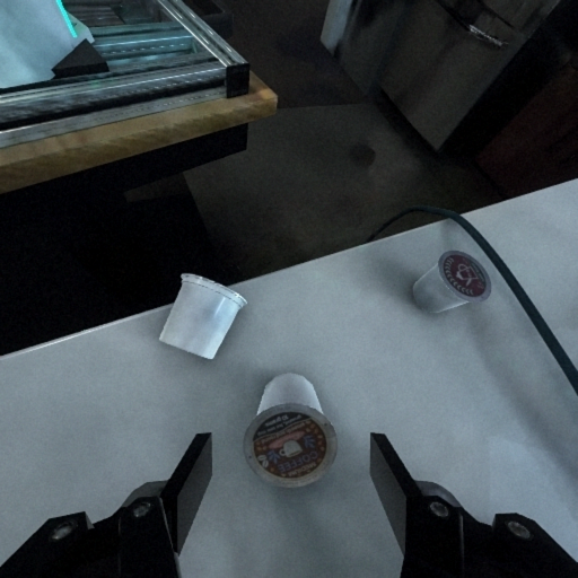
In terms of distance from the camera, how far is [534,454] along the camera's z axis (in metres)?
0.209

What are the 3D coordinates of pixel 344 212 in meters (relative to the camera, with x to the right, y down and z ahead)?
(0.331, -0.451, 1.498)

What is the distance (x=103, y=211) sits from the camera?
405 mm

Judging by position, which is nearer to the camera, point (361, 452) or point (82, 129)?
point (361, 452)

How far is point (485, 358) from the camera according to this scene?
9.43 inches

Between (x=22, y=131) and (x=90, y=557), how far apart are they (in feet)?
1.188

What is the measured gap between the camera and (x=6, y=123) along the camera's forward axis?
0.799 feet

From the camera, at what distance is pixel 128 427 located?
162mm

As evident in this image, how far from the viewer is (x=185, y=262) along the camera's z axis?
1149 mm

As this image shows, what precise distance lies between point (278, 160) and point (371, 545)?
5.608ft

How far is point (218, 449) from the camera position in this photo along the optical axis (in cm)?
16.7

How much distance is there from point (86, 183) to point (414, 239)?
437 mm

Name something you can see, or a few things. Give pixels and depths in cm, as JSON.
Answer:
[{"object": "coffee pod", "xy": [282, 432], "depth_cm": 13.2}]

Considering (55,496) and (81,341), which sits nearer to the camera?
(55,496)

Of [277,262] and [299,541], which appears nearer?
[299,541]

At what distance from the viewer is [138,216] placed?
1.200 metres

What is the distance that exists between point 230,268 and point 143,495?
1024mm

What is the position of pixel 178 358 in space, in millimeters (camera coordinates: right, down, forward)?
(-81, 51, 185)
